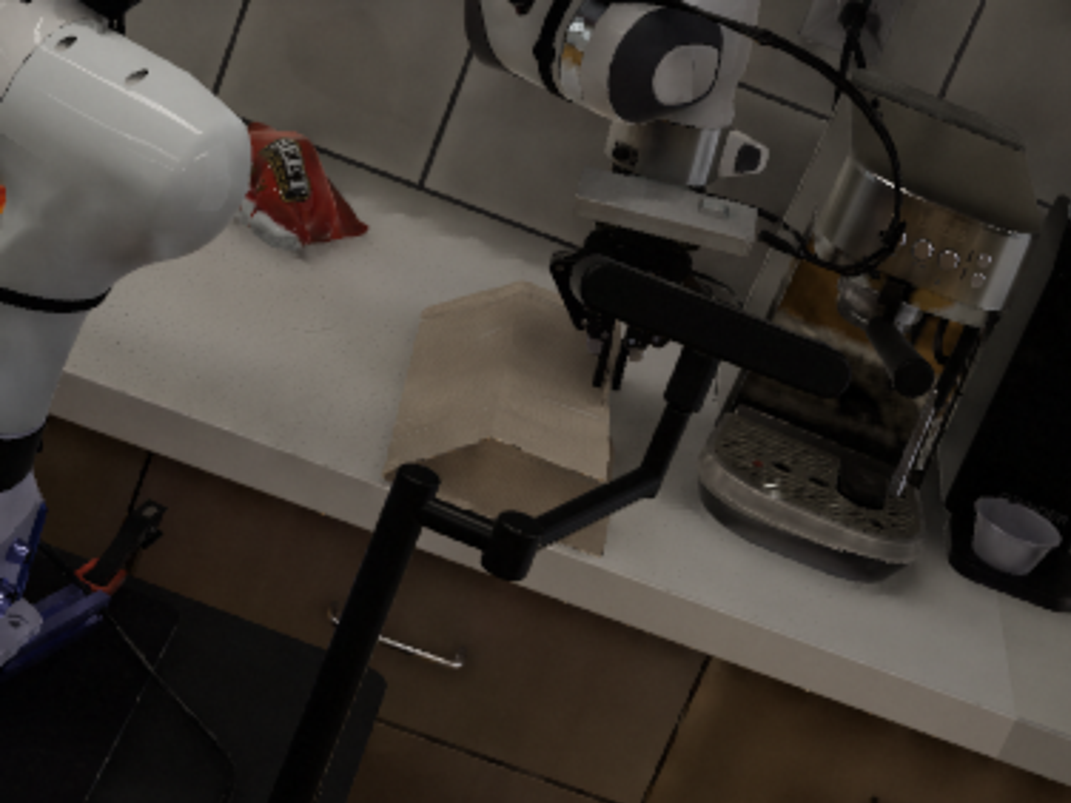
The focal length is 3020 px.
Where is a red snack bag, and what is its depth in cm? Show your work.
Pixel: (286, 197)
Edges: (242, 221), (323, 168)
Apparent span = √((323 - 242)² + (221 - 168)²) = 97 px
Real span ≈ 8.2 cm
Depth = focal length × real span / apparent span = 3020 × 8.2 / 97 = 255.3 cm
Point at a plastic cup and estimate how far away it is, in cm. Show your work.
Pixel: (998, 522)
Edges: (977, 521), (1044, 555)
Apparent span = √((1044 - 977)² + (555 - 521)²) = 75 px
Real span ≈ 6.1 cm
Depth = focal length × real span / apparent span = 3020 × 6.1 / 75 = 245.6 cm
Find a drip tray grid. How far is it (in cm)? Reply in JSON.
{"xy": [744, 439], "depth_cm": 239.8}
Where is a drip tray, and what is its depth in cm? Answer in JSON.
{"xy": [836, 545], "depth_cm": 232.2}
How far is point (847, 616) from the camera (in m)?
2.289
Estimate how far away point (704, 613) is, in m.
2.214
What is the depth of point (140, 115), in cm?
169.2
